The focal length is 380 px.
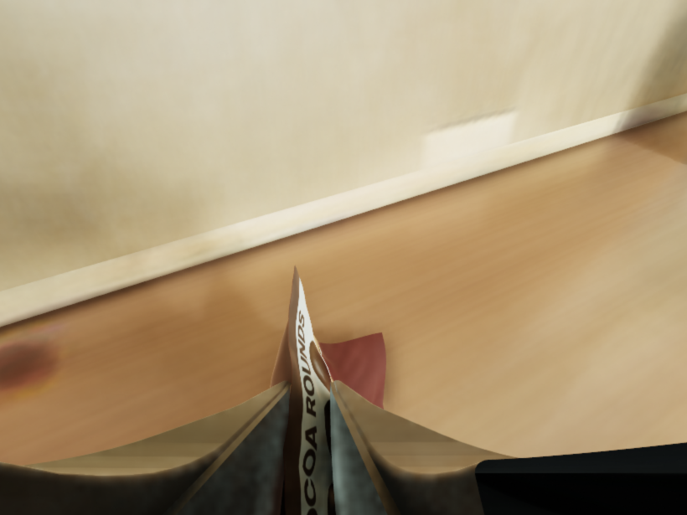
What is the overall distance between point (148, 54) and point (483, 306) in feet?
0.60

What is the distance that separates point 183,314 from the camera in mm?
178

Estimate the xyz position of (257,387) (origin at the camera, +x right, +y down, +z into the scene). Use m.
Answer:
(-0.036, 0.054, 0.152)

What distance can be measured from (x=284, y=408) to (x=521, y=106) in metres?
0.26

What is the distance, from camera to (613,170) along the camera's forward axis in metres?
0.29

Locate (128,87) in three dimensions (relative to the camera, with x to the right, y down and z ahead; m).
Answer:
(-0.083, -0.065, 0.143)

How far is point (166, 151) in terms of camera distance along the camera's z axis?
0.532ft

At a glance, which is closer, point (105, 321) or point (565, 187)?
point (105, 321)

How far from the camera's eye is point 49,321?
17.2 centimetres

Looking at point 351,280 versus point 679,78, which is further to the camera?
point 679,78

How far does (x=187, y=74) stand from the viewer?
151 mm

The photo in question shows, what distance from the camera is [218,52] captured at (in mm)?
152

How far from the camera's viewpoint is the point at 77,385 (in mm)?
148

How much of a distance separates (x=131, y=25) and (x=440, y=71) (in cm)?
15.2

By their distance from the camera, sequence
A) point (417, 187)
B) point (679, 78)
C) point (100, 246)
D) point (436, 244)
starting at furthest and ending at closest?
point (679, 78) → point (417, 187) → point (436, 244) → point (100, 246)

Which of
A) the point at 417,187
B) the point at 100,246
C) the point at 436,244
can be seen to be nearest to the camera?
the point at 100,246

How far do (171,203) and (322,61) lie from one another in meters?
0.10

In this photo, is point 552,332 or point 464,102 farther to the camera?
point 464,102

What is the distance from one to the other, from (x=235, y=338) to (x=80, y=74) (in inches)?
4.69

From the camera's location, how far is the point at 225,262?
20.6 cm

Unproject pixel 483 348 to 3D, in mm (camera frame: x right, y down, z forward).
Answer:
(63, 41, 171)

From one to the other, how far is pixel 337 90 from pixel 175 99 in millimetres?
76

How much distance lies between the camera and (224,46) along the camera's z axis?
0.15 m
